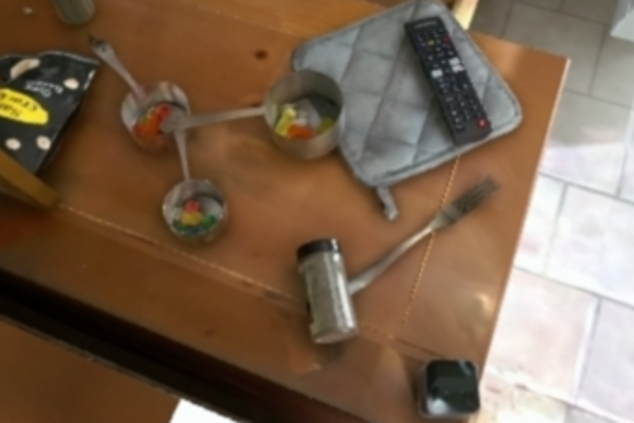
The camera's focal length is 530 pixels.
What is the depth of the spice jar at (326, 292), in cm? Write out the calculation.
Physical span ~ 8.4 cm
Opposite edges: (319, 252), (336, 341)
Span in pixels = sqrt((336 - 319)**2 + (341 - 252)**2) = 91 px
Depth = focal length * physical span / span in pixels = 530 * 8.4 / 91 = 48.9 cm
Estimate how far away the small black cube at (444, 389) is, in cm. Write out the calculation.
Physical span ~ 5.0 cm
Opposite edges: (419, 389), (479, 389)
Span in pixels = 479 - 419 = 60 px
Depth = focal length * physical span / span in pixels = 530 * 5.0 / 60 = 44.2 cm
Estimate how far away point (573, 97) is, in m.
1.65
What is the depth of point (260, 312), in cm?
51.7
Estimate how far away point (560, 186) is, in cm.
153.3
